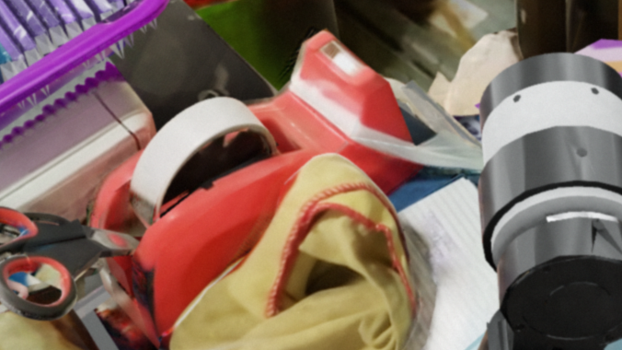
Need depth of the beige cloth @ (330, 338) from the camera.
Around 1.30 m.
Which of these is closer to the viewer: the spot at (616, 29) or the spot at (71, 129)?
the spot at (71, 129)
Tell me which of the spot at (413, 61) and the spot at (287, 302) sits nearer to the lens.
The spot at (287, 302) is closer to the camera.
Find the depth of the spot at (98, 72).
1.39 m or so.
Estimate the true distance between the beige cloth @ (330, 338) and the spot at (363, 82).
I'd say 0.16 m.
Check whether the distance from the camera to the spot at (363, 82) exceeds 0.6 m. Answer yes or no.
Yes.
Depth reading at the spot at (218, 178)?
I'd estimate 1.33 m.
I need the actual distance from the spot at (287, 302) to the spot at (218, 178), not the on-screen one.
It's about 0.08 m.
